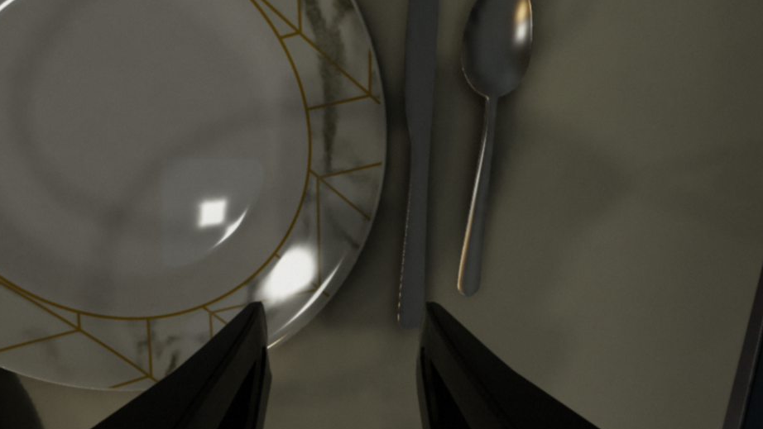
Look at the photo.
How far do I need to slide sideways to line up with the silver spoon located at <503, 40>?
Right: 8.7 cm.
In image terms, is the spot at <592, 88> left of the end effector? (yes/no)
No.
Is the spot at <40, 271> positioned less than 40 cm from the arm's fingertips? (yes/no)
Yes.
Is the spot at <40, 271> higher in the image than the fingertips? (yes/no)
Yes.
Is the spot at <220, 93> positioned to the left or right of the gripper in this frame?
Left.
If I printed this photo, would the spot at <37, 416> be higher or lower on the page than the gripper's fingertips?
Lower.
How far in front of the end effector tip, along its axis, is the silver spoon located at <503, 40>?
14.3 cm.
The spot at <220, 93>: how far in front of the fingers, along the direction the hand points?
11.7 cm.
